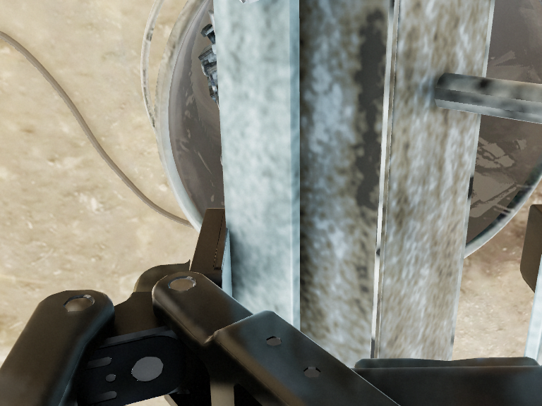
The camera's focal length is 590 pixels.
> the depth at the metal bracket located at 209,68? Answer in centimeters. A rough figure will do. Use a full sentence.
The metal bracket located at 209,68 sits 53 cm from the camera.
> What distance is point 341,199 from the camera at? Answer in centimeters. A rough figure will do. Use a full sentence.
In camera coordinates, point 341,199 has a depth of 13 cm.
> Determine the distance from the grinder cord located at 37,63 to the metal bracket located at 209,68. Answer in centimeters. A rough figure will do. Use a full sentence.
The estimated distance from the metal bracket located at 209,68 to the grinder cord located at 37,63 is 24 cm.
